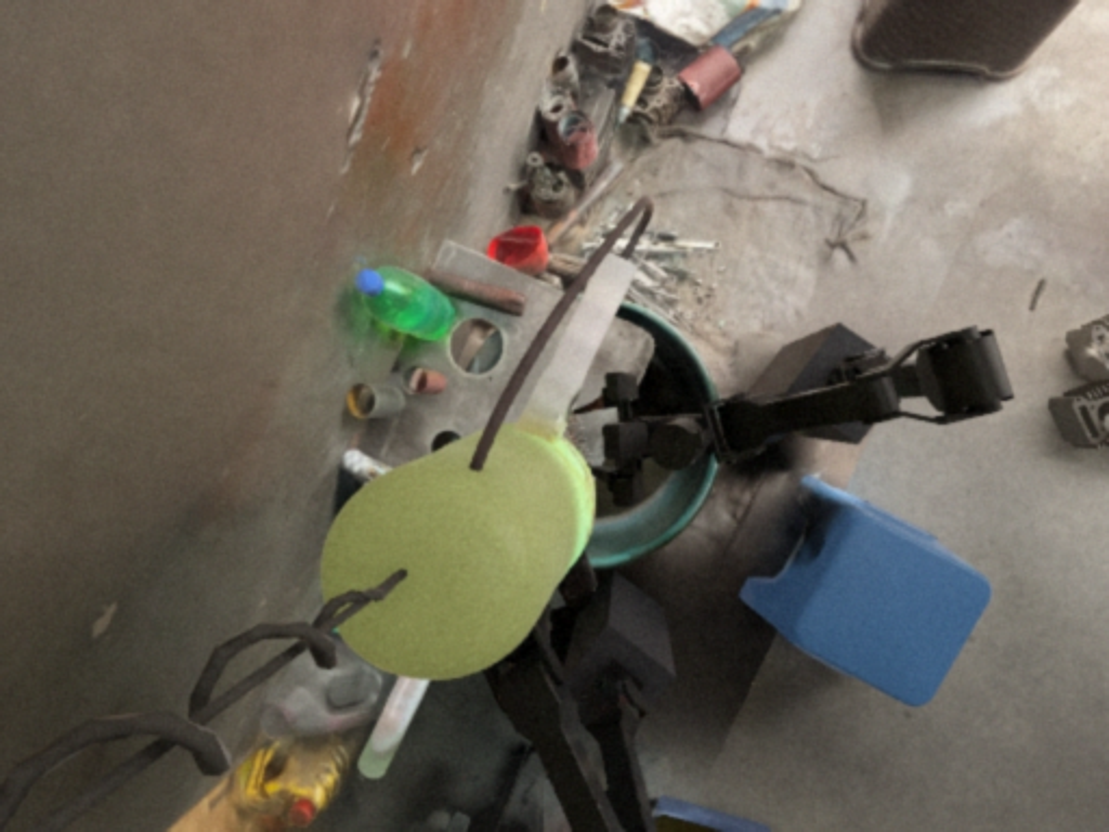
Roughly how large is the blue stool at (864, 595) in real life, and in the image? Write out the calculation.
Real span ≈ 30.4 cm
Edges: (827, 665), (906, 520)
Apparent span = √((906 − 827)² + (665 − 520)²) = 165 px
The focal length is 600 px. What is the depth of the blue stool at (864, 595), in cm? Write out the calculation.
Distance = focal length × real span ÷ apparent span = 600 × 30.4 ÷ 165 = 110.5 cm
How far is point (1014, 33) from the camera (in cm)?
113.3
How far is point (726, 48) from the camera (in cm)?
125.2
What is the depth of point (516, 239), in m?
1.279
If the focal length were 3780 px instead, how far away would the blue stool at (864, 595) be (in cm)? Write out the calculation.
Distance = focal length × real span ÷ apparent span = 3780 × 30.4 ÷ 165 = 696.4 cm
